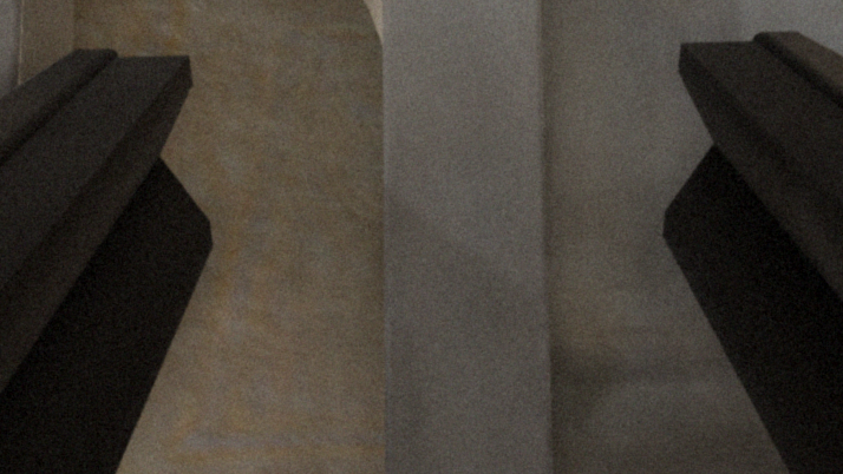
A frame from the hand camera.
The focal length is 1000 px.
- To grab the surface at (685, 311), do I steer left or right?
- Right.
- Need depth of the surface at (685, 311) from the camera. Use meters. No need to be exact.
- Approximately 0.13 m.
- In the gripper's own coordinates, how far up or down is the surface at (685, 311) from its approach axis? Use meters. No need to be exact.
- 0.03 m down.
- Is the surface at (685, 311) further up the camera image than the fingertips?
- No.
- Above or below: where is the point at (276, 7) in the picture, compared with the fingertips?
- Above.
